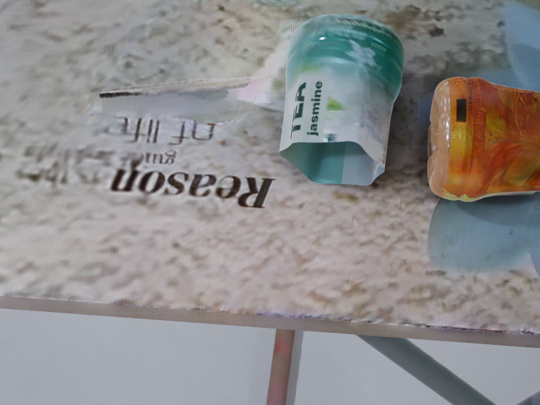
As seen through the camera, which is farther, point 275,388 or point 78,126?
point 275,388

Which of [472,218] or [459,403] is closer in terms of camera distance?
[472,218]

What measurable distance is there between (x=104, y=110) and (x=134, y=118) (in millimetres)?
19

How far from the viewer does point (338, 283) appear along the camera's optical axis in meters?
1.25

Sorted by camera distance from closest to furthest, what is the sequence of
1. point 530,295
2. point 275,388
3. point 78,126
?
point 530,295 < point 78,126 < point 275,388

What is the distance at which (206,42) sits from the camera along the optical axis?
1.34 meters

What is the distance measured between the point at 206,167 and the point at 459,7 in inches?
7.03

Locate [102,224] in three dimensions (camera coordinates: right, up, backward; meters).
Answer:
(-0.094, -0.012, -1.281)

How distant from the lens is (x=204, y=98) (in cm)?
131.8

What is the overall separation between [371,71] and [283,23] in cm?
10.8

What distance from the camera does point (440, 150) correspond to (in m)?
1.22

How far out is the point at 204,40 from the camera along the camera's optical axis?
4.390 feet

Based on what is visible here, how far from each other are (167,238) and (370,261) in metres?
0.11

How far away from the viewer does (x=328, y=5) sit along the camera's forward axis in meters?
1.34

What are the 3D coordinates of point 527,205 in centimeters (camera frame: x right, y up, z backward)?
(14.2, -0.2, -126.4)

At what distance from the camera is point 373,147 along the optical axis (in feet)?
4.06

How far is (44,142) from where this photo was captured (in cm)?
131.3
